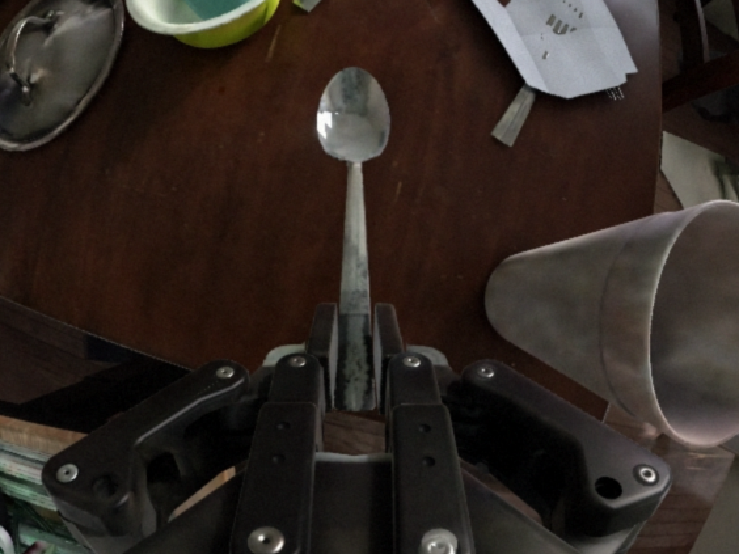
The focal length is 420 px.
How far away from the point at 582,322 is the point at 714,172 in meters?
1.52

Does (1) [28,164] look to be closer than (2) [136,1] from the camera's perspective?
No

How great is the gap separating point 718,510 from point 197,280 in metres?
1.30

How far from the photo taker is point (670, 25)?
1.10m

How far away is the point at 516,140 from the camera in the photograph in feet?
1.01

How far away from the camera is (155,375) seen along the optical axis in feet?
2.27

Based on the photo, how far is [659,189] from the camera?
109.7cm

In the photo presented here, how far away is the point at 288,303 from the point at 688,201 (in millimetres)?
1379

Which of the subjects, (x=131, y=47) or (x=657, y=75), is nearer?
(x=131, y=47)

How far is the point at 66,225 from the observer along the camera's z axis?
0.29m

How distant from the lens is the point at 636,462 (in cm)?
6.8

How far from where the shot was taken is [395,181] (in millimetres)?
305

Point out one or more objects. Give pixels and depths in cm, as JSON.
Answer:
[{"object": "tall cup", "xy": [638, 334], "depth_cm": 11.3}, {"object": "silver spoon", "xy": [343, 100], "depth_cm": 19.8}, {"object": "chair", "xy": [691, 88], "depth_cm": 36.6}, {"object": "silver pot lid", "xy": [72, 70], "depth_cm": 28.5}, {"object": "silver cutlery handle", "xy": [505, 134], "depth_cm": 30.5}, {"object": "white napkin", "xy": [578, 50], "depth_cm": 30.6}]

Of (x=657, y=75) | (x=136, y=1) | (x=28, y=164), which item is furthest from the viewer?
(x=657, y=75)

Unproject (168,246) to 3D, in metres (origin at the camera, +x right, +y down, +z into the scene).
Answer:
(-0.153, -0.024, 0.297)

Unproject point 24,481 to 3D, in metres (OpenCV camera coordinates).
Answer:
(-0.301, 0.177, 0.250)

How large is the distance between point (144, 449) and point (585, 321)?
0.15 m

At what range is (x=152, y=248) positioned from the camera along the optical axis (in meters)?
0.30
